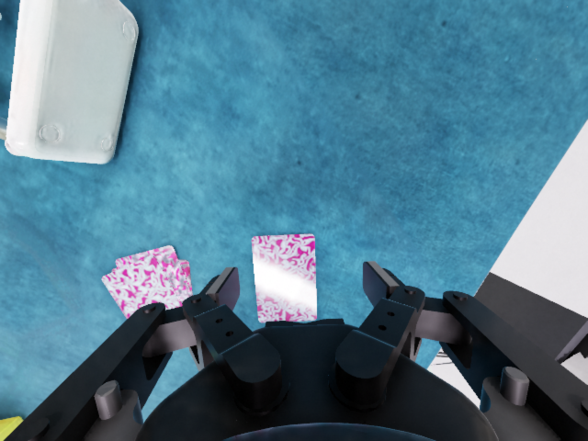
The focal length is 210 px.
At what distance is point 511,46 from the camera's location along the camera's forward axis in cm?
16.5

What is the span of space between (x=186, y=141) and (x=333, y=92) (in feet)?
0.418

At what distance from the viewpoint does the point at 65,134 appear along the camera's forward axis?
0.445 feet

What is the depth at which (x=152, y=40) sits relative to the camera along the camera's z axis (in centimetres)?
16.4

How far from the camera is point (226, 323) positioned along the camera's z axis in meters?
0.074

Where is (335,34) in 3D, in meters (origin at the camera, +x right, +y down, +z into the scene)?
(0.032, -0.143, 0.163)

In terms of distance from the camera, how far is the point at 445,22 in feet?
0.530

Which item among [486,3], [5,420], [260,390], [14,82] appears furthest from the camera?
[5,420]

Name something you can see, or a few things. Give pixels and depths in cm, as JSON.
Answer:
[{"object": "pink card", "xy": [292, 279], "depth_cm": 19.8}]

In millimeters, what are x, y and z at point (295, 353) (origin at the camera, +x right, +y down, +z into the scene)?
(0, 42, 68)

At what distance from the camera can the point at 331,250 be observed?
196mm

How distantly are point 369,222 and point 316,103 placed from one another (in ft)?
0.364

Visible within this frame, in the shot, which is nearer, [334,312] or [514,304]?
[334,312]

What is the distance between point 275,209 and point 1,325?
0.975ft

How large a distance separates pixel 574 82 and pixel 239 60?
0.267 meters

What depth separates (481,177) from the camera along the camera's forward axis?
183 mm

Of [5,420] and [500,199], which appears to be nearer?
[500,199]

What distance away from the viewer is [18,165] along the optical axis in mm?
182
